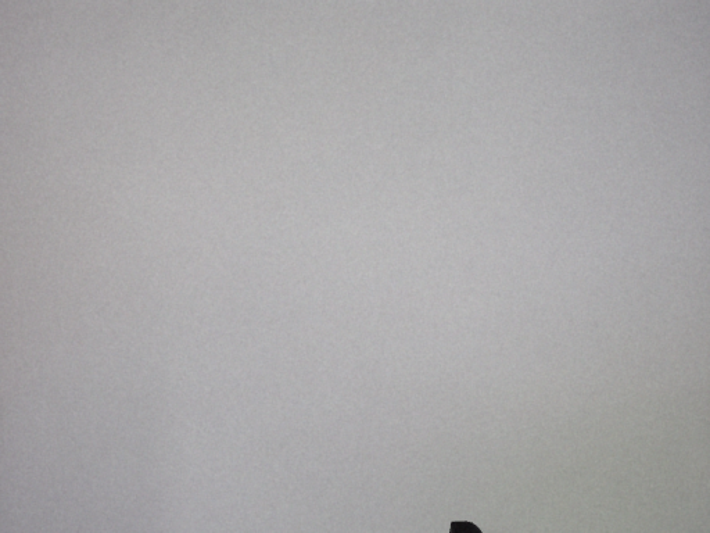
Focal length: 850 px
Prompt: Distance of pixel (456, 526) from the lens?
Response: Depth: 10.2 centimeters.

